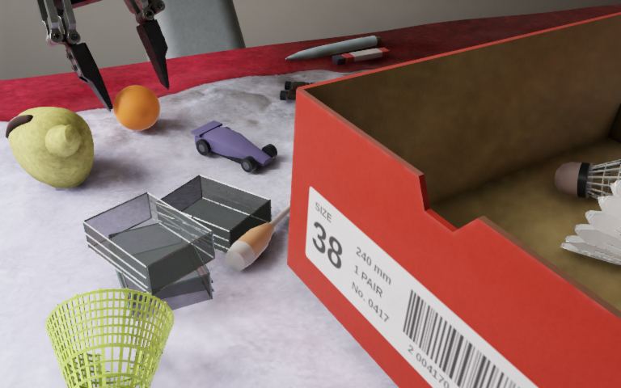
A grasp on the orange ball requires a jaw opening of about four centimetres.
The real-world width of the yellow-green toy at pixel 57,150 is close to six centimetres.
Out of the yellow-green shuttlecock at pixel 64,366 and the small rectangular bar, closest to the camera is the yellow-green shuttlecock.
